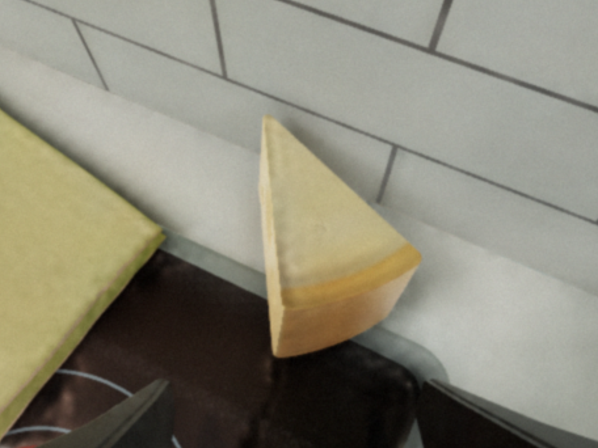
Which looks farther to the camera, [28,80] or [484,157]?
[28,80]

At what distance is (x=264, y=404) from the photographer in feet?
0.522

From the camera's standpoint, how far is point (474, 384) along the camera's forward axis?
0.167m

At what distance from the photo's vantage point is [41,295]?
0.529 feet

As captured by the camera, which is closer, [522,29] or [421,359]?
[522,29]

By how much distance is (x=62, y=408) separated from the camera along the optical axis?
0.157m

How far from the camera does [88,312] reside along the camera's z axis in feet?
0.536

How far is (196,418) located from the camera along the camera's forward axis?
15.7 cm

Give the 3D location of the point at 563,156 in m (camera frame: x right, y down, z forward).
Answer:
(0.055, -0.014, 0.131)

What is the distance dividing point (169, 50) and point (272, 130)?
37 mm

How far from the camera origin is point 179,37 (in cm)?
15.3

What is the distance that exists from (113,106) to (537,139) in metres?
0.133

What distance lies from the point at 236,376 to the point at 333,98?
78 mm

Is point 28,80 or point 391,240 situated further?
point 28,80

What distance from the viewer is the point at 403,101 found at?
13.7 centimetres

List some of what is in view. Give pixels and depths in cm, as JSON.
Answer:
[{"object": "cheese wedge", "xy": [365, 274], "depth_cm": 13.6}]

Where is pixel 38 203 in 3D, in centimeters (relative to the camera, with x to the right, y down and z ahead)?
(-7.7, -0.6, 17.1)

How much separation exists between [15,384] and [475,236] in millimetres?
135
